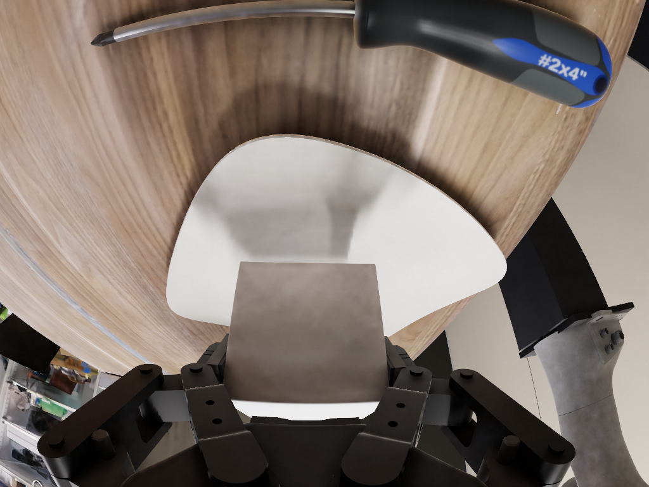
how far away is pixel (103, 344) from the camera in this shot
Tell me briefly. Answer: Pixel (103, 344) appears at a camera distance of 412 millimetres.
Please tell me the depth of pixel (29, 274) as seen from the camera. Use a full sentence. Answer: The distance from the camera to pixel (29, 274) comes out to 239 millimetres.
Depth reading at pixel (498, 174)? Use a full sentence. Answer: From the viewpoint of this photo, pixel (498, 174) is 156 millimetres away.
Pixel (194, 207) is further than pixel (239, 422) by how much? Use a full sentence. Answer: Seen from the camera, pixel (194, 207) lies further off than pixel (239, 422) by about 84 millimetres.
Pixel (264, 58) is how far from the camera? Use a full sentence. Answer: From the viewpoint of this photo, pixel (264, 58) is 107 millimetres away.
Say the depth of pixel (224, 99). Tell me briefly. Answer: Along the camera's viewing axis, pixel (224, 99) is 121 millimetres out.
